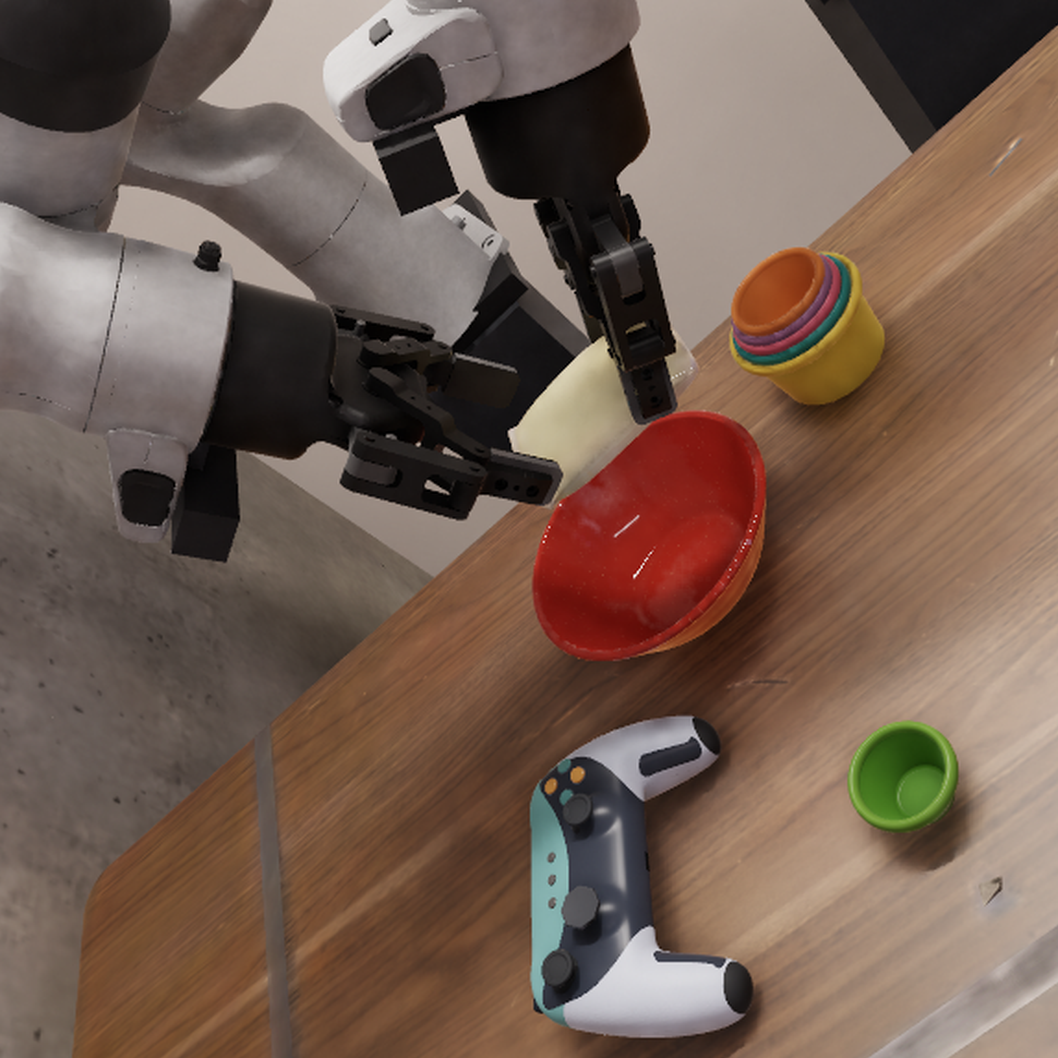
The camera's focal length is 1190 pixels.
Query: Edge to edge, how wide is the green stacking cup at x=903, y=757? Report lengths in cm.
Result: 5.0
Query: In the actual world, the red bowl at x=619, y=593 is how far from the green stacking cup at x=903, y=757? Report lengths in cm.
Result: 22.9
